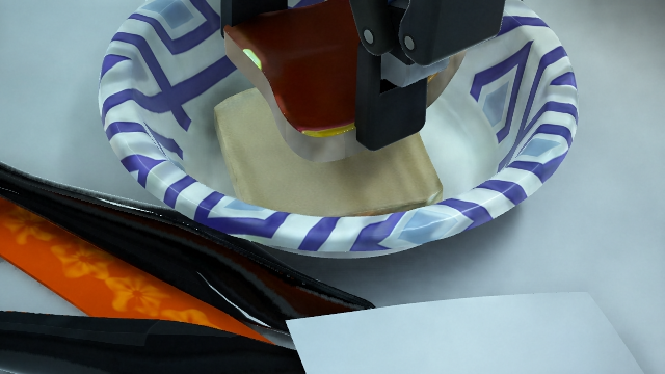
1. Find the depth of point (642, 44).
756 millimetres.
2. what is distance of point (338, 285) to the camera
661 millimetres.
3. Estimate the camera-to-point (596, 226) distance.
683 millimetres.
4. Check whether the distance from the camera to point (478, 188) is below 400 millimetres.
No.
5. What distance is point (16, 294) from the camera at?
656 millimetres.
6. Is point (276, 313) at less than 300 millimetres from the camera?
No.
